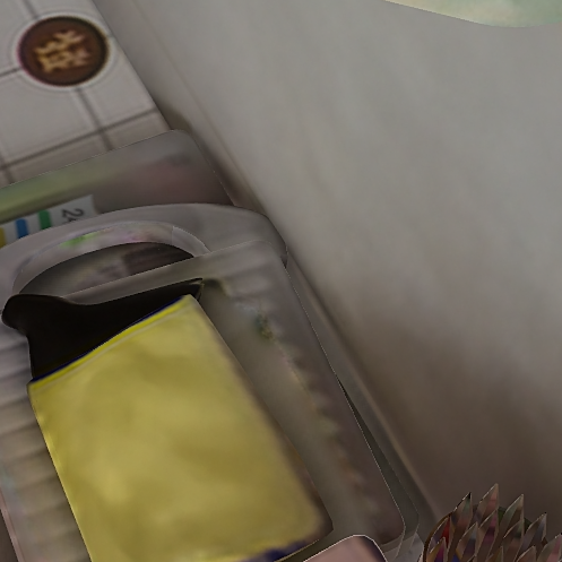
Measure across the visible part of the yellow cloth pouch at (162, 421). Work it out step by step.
Actual size ≈ 8.3 cm
Edges: (54, 464), (254, 386)
Size in pixels = √((254 − 54)² + (464 − 386)²) = 215 px
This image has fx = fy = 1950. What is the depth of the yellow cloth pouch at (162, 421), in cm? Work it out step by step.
Depth = focal length × actual size / size in pixels = 1950 × 8.3 / 215 = 75.3 cm
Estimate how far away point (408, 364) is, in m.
0.74
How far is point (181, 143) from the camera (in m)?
0.88
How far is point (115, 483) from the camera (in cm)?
73.5
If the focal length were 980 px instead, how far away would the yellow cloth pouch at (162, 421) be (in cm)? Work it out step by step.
Depth = focal length × actual size / size in pixels = 980 × 8.3 / 215 = 37.8 cm
